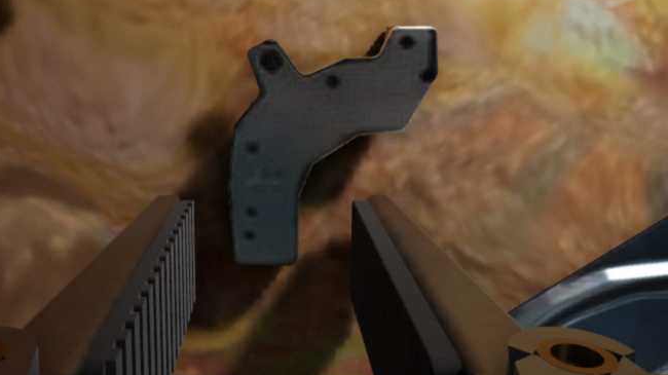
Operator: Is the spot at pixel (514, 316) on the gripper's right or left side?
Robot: right
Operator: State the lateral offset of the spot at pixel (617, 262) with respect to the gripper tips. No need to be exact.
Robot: right by 7 centimeters
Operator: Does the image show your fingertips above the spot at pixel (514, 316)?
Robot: yes
